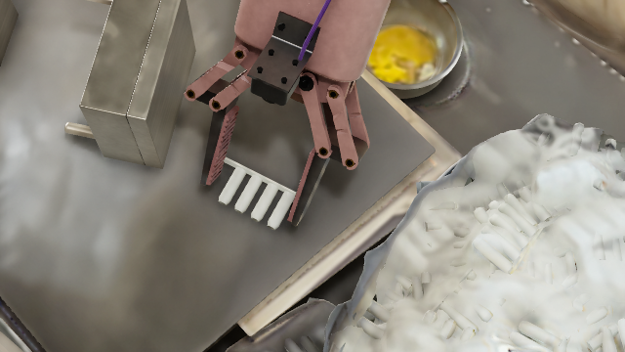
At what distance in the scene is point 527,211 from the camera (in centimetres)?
68.6

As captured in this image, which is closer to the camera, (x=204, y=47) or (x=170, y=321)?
(x=170, y=321)

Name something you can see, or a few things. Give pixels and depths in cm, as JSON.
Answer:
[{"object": "silver mould block", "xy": [119, 117], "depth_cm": 65.7}, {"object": "grey basin", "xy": [462, 176], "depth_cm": 69.8}]

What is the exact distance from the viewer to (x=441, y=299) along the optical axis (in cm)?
65.5

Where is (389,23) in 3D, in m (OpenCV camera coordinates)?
(0.066, -0.131, 0.886)

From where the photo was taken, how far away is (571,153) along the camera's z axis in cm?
70.1

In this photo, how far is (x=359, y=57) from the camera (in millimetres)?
628

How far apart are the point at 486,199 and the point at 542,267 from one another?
0.063 m

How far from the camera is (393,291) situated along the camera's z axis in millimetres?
670

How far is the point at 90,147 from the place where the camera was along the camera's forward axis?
0.743 m

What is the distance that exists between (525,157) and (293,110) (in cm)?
17.1

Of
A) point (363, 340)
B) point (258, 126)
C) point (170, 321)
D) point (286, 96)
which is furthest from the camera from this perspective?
point (258, 126)

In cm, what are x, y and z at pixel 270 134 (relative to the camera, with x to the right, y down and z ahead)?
(-3.1, -3.0, 74.9)

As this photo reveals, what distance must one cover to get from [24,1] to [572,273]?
44.9 cm

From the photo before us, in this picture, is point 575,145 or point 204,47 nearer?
point 575,145

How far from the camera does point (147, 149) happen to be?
0.702m

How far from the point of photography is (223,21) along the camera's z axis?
779mm

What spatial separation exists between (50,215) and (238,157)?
0.139 m
